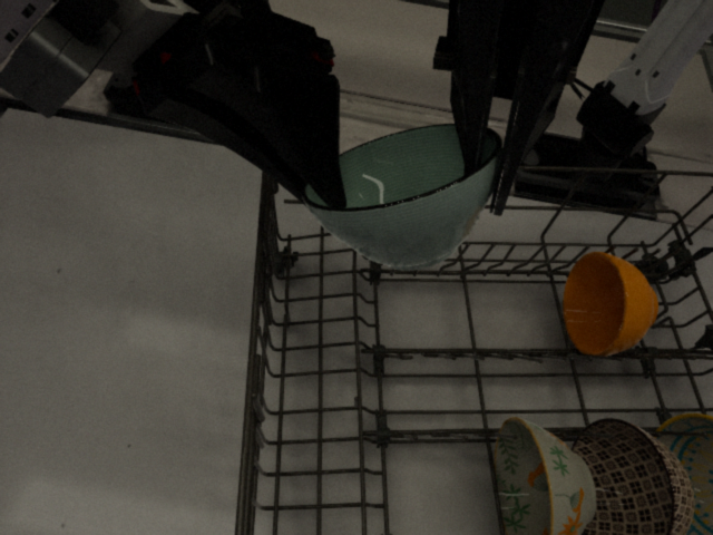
Let me know the depth of the orange yellow bowl at (592, 319). Report lengths in centimeters. Tell me briefly.
The range from the camera to the orange yellow bowl at (592, 319) is 58.2 cm.
Let me know the depth of the spot at pixel (615, 395). Report lengths in centimeters. Tell me briefly.
The range from the camera to the spot at pixel (615, 395) is 58.7 cm.
Let me know the depth of the grey metal dish rack at (652, 273). Report lengths in centimeters. Tell me briefly.
The range from the camera to the grey metal dish rack at (652, 273) is 61.7 cm.
Let me know the depth of the spot at pixel (309, 368). Report lengths in centimeters. Tell me briefly.
The range from the camera to the spot at pixel (309, 368) is 57.8 cm.
Let me know the depth of the spot at pixel (256, 287). Report lengths in centimeters. Tell me briefly.
The range from the camera to the spot at pixel (256, 287) is 34.9 cm.
Let me know the depth of the spot at pixel (469, 383). Report lengths in centimeters. Tell me briefly.
The range from the camera to the spot at pixel (469, 383) is 58.2 cm.
